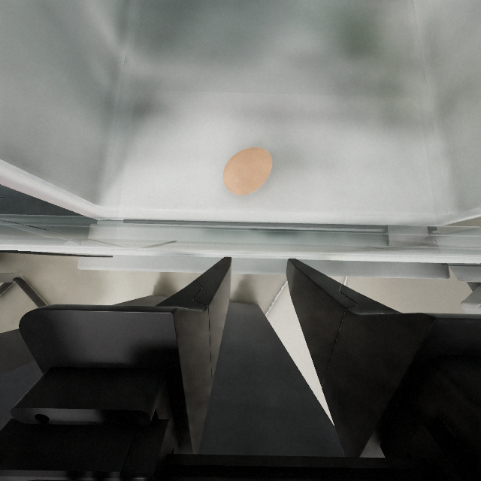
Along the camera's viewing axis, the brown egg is 18.5 centimetres out.
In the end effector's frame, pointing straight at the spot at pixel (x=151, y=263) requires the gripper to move down.
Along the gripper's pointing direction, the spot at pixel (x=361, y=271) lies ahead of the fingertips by 12.9 centimetres.
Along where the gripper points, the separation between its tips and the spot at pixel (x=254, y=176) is 10.3 centimetres.
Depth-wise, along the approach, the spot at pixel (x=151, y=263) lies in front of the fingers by 13.2 centimetres.
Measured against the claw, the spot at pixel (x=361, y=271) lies right.
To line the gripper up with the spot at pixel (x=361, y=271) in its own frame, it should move 15.4 centimetres to the right and 8.4 centimetres down.
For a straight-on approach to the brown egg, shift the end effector 0.8 centimetres to the left and 4.3 centimetres up.
